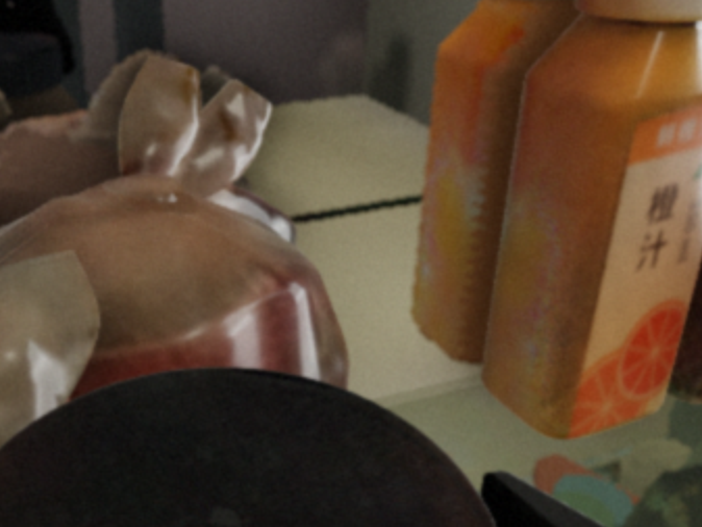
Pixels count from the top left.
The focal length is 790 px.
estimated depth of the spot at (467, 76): 27.4 cm
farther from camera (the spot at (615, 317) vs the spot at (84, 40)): the spot at (615, 317)
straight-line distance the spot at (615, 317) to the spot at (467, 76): 9.3 cm
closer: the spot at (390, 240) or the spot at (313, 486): the spot at (313, 486)
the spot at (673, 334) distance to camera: 30.6 cm
